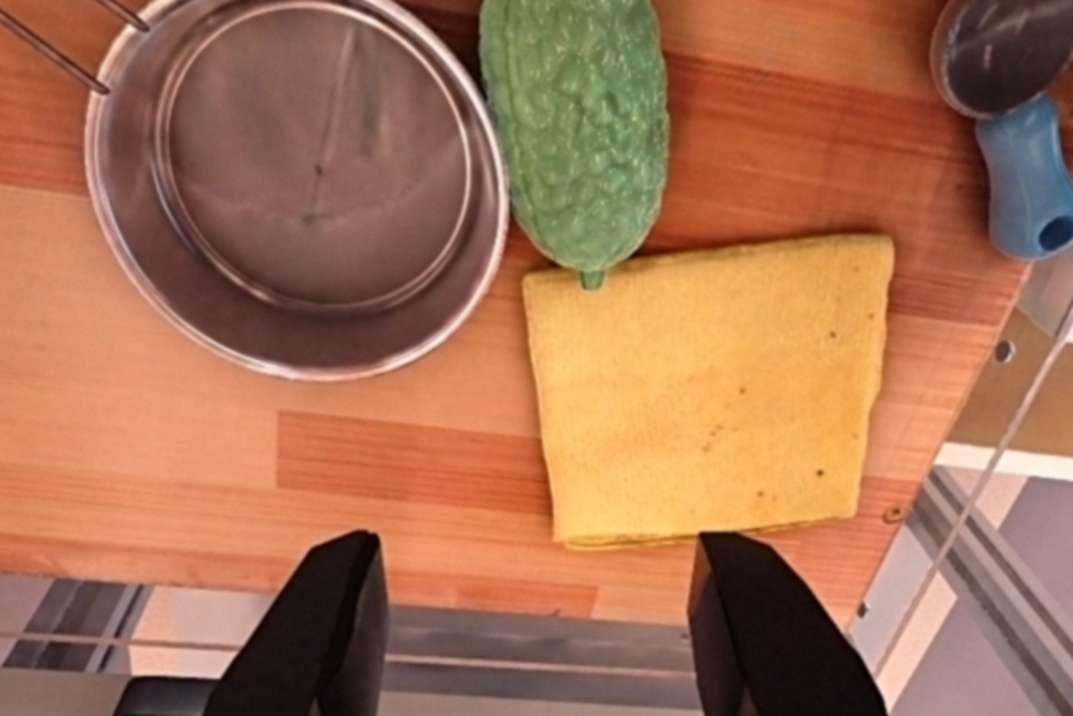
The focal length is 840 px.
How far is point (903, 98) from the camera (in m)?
0.22
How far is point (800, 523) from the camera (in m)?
0.29
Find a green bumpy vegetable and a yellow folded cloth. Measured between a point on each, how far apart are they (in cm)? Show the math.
Green bumpy vegetable: pixel (560, 49), depth ≈ 17.3 cm
Yellow folded cloth: pixel (642, 420), depth ≈ 26.4 cm
Gap across the image ≈ 8.2 cm
Depth gap = 26.4 − 17.3 = 9.1 cm
Total distance = √(gap across the image² + depth gap²) = √(8.2² + 9.1²) = 12.2 cm
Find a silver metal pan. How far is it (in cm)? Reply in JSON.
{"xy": [253, 209], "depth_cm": 22.5}
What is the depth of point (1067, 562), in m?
1.03
